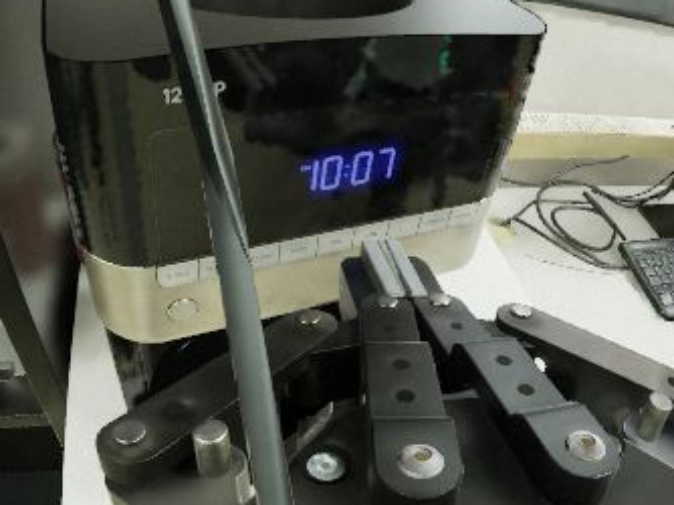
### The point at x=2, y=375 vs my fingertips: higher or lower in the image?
In the image, the point at x=2, y=375 appears lower than the fingertips.

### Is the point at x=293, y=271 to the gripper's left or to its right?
For alignment with the point at x=293, y=271, the direction of travel is left.

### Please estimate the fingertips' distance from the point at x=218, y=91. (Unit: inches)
The point at x=218, y=91 sits 2.8 in from the gripper's fingertips.

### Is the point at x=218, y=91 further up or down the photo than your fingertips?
The point at x=218, y=91 is further up in the photo.

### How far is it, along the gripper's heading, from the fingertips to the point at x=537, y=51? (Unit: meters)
Depth-wise, along the approach, the point at x=537, y=51 lies in front of the fingers by 0.065 m.

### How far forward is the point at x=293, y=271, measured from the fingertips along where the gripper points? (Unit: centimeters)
The axial distance from the jaws to the point at x=293, y=271 is 5.9 cm.

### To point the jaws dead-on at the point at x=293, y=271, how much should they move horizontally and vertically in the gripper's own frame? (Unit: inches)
The in-plane displacement from the gripper axis to the point at x=293, y=271 amounts to 0.9 in to the left and 1.2 in down.

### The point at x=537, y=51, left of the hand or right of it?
For alignment with the point at x=537, y=51, the direction of travel is right.

